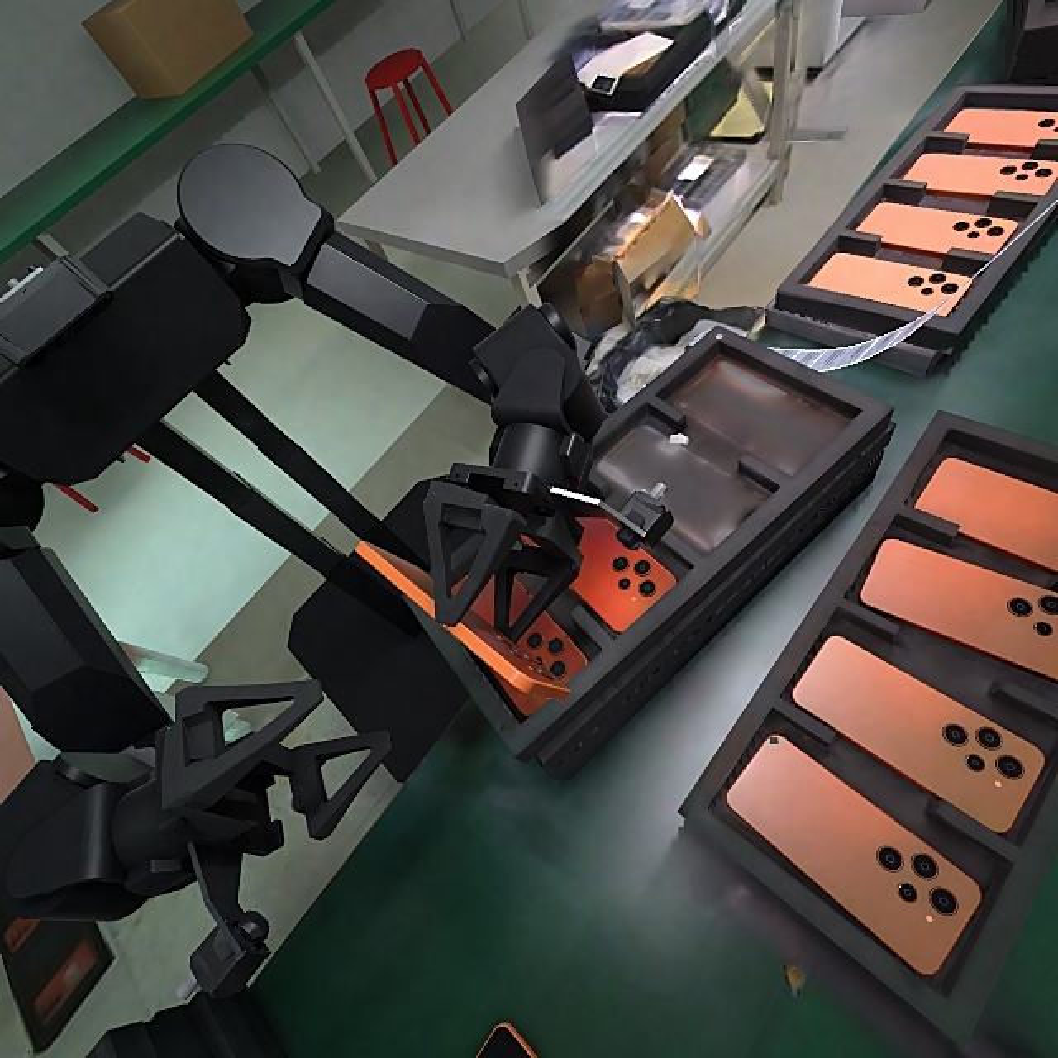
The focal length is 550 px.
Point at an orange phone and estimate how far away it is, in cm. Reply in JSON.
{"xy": [503, 658], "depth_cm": 31.3}
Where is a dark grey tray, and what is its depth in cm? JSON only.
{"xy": [991, 281], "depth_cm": 64.0}
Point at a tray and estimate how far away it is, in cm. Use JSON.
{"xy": [566, 767], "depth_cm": 54.0}
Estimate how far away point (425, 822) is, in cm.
60.2
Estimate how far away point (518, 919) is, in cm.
53.1
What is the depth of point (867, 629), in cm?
51.2
